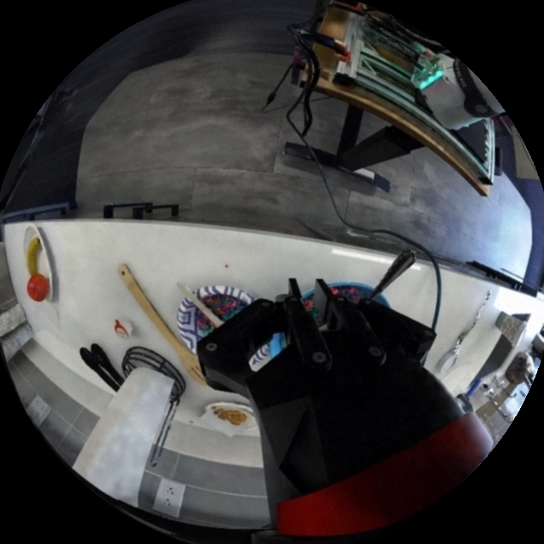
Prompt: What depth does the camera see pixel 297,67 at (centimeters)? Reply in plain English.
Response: From where the picture was taken, pixel 297,67 is about 25.9 centimeters away.

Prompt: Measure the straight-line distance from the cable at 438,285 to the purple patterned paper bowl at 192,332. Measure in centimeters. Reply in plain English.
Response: Taking depth into account, the cable at 438,285 and the purple patterned paper bowl at 192,332 are 42.1 centimeters apart.

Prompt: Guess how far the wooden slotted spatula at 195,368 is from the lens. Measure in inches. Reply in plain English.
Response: The wooden slotted spatula at 195,368 sits 13.2 inches from the camera.

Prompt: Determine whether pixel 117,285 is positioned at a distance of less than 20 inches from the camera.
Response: Yes

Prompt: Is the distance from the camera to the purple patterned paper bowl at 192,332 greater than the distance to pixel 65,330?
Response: No

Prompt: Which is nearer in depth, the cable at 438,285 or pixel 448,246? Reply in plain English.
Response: For the cable at 438,285 versus pixel 448,246, closer to the camera is the cable at 438,285.

